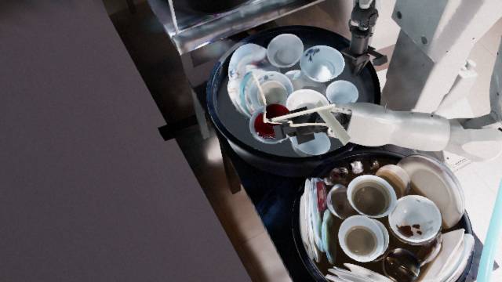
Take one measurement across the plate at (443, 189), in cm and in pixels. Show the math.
True size: about 21.6 cm
Opposite edges: (410, 156), (461, 215)
Size in pixels = sqrt((461 - 410)^2 + (215 - 156)^2) = 78 px
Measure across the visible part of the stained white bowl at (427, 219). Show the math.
True size: about 14.4 cm
Opposite edges: (404, 239), (427, 199)
Size in pixels = sqrt((427 - 404)^2 + (239 - 199)^2) = 46 px
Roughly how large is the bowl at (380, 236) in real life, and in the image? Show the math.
True size: about 13.8 cm
Opposite edges: (343, 221), (378, 256)
Size in pixels = sqrt((378 - 343)^2 + (256 - 221)^2) = 49 px
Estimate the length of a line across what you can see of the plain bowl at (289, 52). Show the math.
True size: about 13.5 cm
Opposite edges: (266, 50), (303, 50)
Size in pixels = 303 - 266 = 37 px
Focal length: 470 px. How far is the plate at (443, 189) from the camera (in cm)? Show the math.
Depth = focal length * true size / size in pixels = 470 * 21.6 / 78 = 130.2 cm
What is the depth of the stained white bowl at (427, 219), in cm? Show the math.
Depth = focal length * true size / size in pixels = 470 * 14.4 / 46 = 147.1 cm
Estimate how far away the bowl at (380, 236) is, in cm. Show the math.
Depth = focal length * true size / size in pixels = 470 * 13.8 / 49 = 132.4 cm
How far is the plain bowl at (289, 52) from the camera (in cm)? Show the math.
Depth = focal length * true size / size in pixels = 470 * 13.5 / 37 = 171.5 cm
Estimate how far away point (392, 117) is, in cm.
127.3
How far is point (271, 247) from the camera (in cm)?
222.1
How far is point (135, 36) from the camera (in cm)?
293.5
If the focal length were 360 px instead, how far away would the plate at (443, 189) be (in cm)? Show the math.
Depth = focal length * true size / size in pixels = 360 * 21.6 / 78 = 99.7 cm
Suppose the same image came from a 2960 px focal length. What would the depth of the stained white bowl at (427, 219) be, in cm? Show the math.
Depth = focal length * true size / size in pixels = 2960 * 14.4 / 46 = 926.6 cm
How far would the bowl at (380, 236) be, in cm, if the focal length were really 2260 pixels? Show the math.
Depth = focal length * true size / size in pixels = 2260 * 13.8 / 49 = 636.5 cm
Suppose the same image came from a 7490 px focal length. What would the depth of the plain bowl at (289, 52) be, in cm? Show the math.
Depth = focal length * true size / size in pixels = 7490 * 13.5 / 37 = 2732.8 cm
